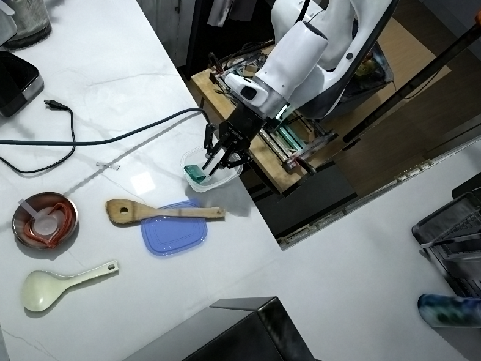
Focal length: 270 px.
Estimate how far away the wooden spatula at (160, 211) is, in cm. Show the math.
True span ≈ 29.2 cm
Opposite edges: (107, 211), (224, 211)
Span in pixels = 224 - 107 = 117 px
Distance = focal length · true span / span in pixels = 270 · 29.2 / 117 = 67.4 cm
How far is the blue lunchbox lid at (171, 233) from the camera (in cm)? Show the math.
True span ≈ 16.1 cm
Opposite edges: (143, 240), (206, 225)
Span in pixels = √((206 - 143)² + (240 - 225)²) = 65 px
Distance = focal length · true span / span in pixels = 270 · 16.1 / 65 = 66.9 cm
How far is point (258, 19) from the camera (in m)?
1.797
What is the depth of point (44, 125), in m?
0.723
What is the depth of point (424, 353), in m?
0.674
